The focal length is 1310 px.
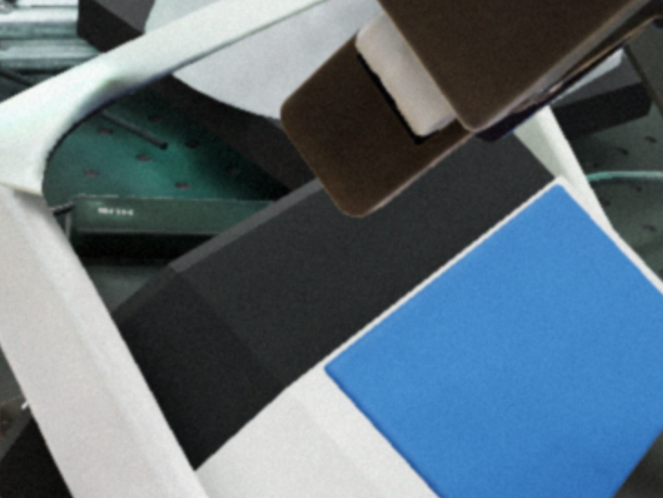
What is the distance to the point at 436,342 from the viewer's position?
0.297 metres

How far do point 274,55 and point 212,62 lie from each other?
2.6cm

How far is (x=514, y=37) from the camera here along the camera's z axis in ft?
0.467

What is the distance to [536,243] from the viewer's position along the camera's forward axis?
340 mm

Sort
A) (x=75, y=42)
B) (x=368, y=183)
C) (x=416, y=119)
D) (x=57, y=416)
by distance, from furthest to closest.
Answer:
(x=75, y=42) → (x=57, y=416) → (x=368, y=183) → (x=416, y=119)

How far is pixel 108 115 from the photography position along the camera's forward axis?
55.3 centimetres

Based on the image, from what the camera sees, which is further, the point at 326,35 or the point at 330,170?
the point at 326,35

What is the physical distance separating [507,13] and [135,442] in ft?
0.461

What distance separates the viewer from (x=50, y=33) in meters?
0.582

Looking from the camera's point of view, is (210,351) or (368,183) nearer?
(368,183)

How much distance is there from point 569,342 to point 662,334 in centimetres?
3.7

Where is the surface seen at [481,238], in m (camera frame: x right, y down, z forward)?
(0.038, -0.003, 0.332)

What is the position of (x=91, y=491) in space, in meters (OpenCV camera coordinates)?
(-0.047, 0.048, 0.265)

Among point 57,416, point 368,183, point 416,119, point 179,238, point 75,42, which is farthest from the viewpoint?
point 75,42

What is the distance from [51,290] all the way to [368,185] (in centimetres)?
8.1

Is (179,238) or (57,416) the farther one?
(179,238)

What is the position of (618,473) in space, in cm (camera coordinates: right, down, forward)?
(6.7, 5.3, 30.3)

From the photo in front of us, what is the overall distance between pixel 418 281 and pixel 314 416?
56 millimetres

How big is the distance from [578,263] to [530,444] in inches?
2.68

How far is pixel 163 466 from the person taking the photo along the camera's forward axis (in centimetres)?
25.4

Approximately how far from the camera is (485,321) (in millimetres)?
310

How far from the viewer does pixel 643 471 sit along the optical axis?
1.394ft

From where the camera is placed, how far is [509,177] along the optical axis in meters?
0.356
